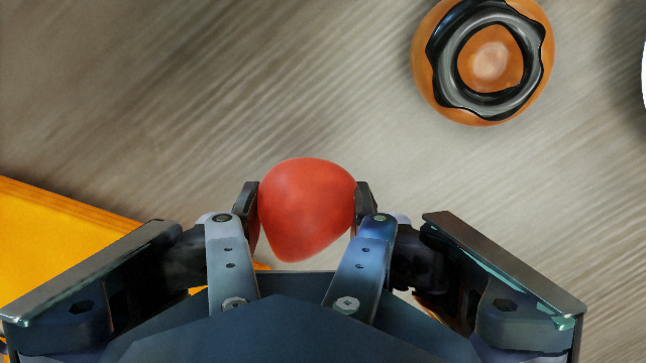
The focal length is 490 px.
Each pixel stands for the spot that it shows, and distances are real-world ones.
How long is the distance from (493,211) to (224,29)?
0.534ft

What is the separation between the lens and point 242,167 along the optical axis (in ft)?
0.812

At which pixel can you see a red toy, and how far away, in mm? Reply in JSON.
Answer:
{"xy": [297, 215], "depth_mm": 180}

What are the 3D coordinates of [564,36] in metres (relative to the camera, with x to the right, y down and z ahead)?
(0.112, -0.067, 0.226)

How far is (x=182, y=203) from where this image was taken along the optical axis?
254 millimetres

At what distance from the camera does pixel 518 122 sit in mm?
240

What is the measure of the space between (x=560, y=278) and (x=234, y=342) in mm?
251

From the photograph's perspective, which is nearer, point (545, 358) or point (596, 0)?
point (545, 358)

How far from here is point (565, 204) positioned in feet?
0.836

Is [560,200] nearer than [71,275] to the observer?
No

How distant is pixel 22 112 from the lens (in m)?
0.238

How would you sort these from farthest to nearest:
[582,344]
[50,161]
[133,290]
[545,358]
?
1. [582,344]
2. [50,161]
3. [133,290]
4. [545,358]

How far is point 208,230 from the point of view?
0.154m

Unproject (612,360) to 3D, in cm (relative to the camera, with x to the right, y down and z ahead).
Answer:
(17.2, 10.7, 29.0)

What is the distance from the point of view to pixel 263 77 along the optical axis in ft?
0.761

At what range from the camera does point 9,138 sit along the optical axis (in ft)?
0.794

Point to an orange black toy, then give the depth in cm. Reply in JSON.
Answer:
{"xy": [503, 73], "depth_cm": 20.9}

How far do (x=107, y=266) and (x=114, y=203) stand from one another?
13.2cm

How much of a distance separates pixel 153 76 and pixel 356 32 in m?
0.098
